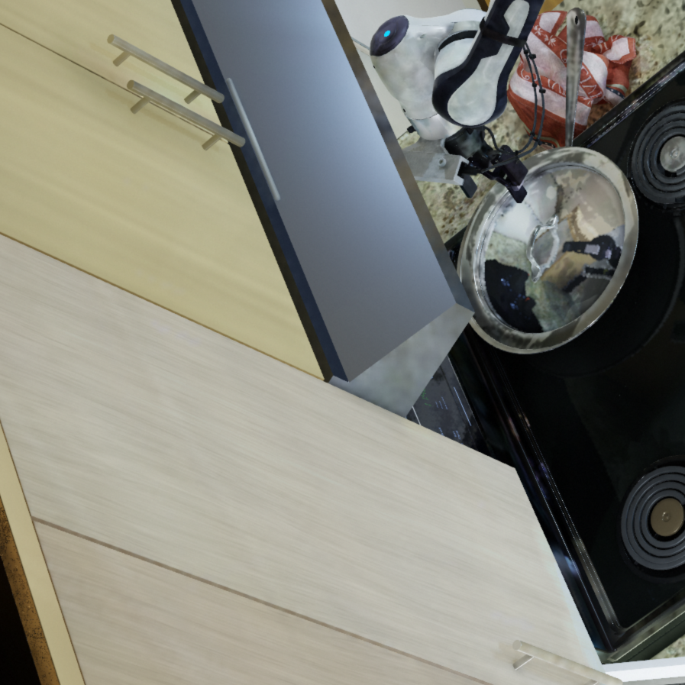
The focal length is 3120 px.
the depth at the burner at x=680, y=151? Reply in plain English. It's roughly 4.55 m from the lens.
Check if point x=289, y=401 is closer to camera than point x=165, y=608. no
What depth does the camera see point x=431, y=514 at? Reply in plain English. It's roughly 3.62 m from the lens.
